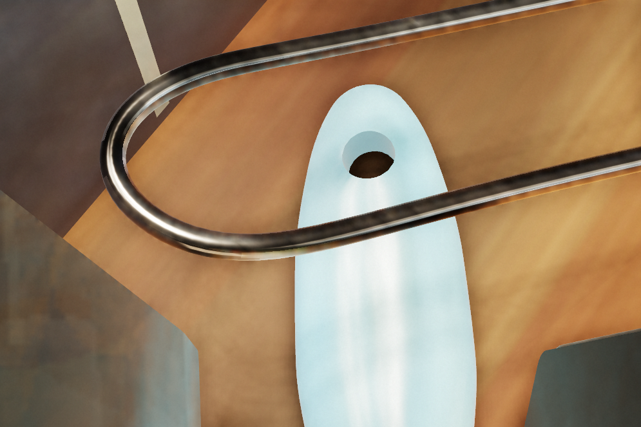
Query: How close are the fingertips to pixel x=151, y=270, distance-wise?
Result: about 33 mm
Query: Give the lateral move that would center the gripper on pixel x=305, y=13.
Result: left by 3 mm
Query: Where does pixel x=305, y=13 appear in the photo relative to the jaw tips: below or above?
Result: above
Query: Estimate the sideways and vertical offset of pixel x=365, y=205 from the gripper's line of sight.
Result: right by 2 mm and up by 10 mm
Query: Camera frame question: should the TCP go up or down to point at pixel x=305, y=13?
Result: up
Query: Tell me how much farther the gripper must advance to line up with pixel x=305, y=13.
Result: about 51 mm
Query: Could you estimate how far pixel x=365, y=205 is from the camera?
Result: about 90 mm
